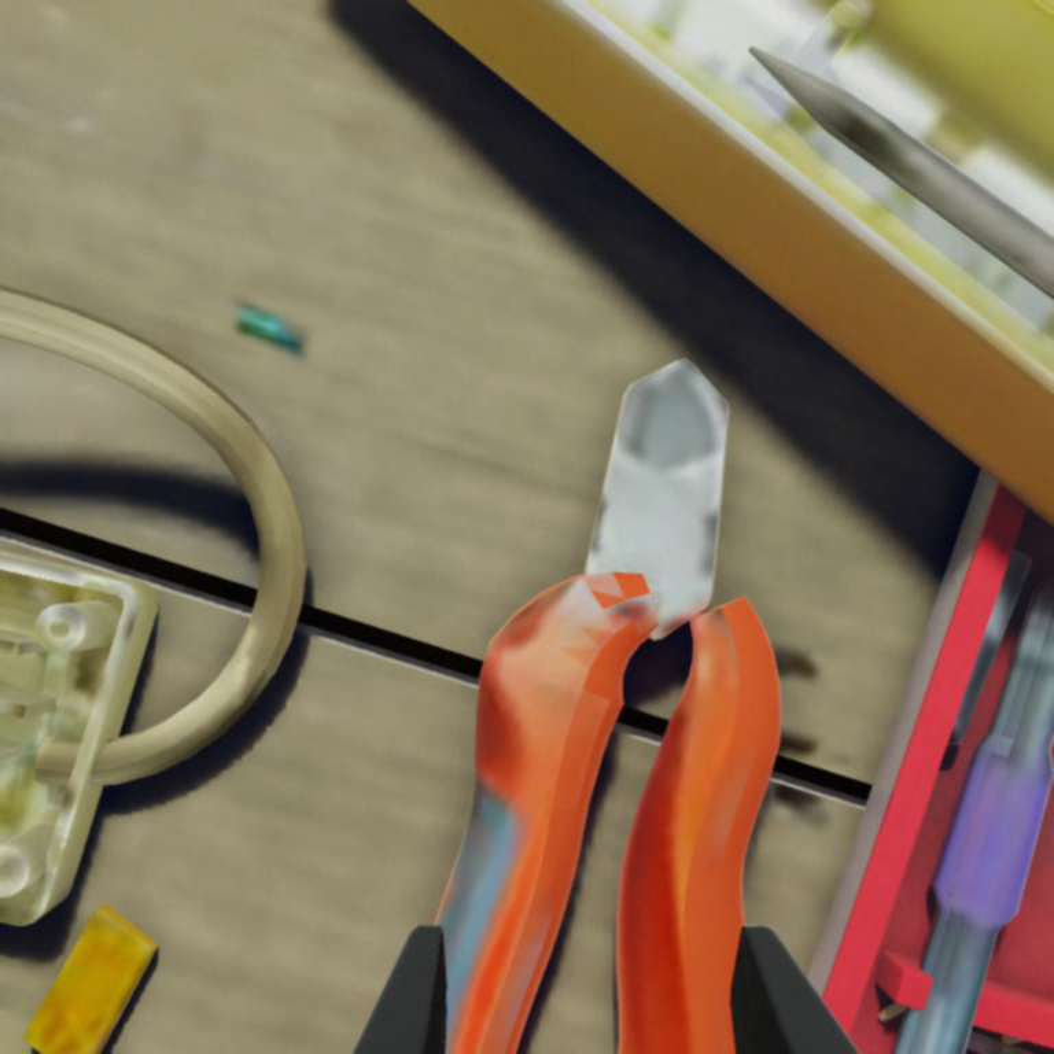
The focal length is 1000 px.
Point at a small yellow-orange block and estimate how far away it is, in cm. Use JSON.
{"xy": [72, 1001], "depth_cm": 17.2}
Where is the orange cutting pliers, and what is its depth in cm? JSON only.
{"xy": [670, 961], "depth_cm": 15.9}
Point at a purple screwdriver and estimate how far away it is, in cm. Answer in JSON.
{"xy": [970, 854], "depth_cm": 17.1}
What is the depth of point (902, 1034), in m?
0.173
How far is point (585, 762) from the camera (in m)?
0.162
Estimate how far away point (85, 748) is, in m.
0.167
